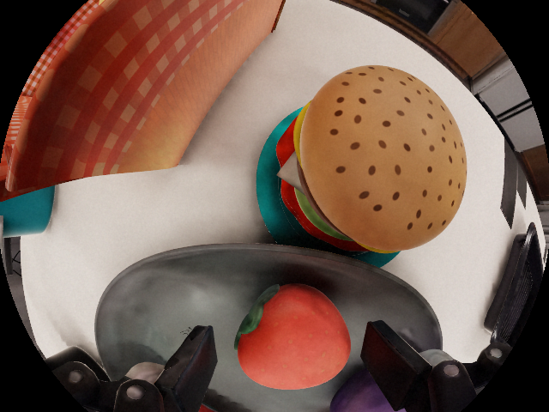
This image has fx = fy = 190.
In camera coordinates, the spot at pixel x=286, y=214 has a depth of 9.7 cm.
In camera coordinates, the red strawberry at x=316, y=336 has a depth of 5.5 cm.
In camera coordinates, the toy hamburger at x=408, y=173 has a depth of 3.7 cm.
In camera coordinates, the spot at pixel x=338, y=34 has a depth of 11.0 cm.
In camera coordinates, the spot at pixel x=209, y=230 has a depth of 10.6 cm.
In camera coordinates, the spot at pixel x=175, y=151 has a depth of 9.3 cm.
In this image, the depth of the spot at pixel x=225, y=83 is roughly 10.6 cm.
From the camera's viewpoint, the closer of the spot at pixel x=99, y=178 and the spot at pixel x=329, y=214 is the spot at pixel x=329, y=214.
